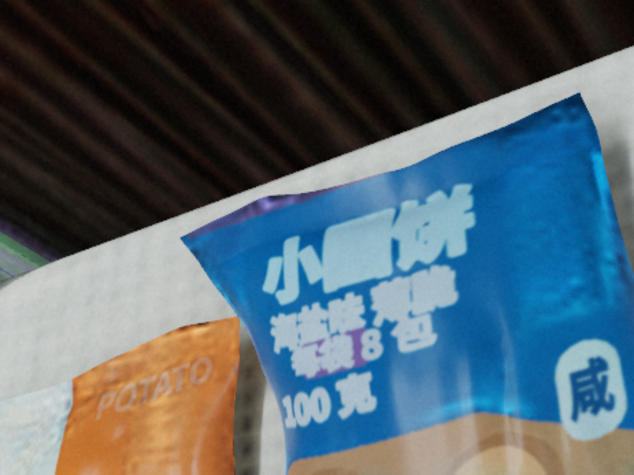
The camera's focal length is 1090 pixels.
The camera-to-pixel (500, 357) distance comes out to 25 centimeters.
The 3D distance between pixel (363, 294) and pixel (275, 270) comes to 3 centimeters.
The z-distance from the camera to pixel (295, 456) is 28 centimeters.
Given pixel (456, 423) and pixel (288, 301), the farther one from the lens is pixel (288, 301).
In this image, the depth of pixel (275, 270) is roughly 30 centimeters.
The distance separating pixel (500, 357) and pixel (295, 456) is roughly 6 centimeters.
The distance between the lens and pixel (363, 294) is 28 centimeters.
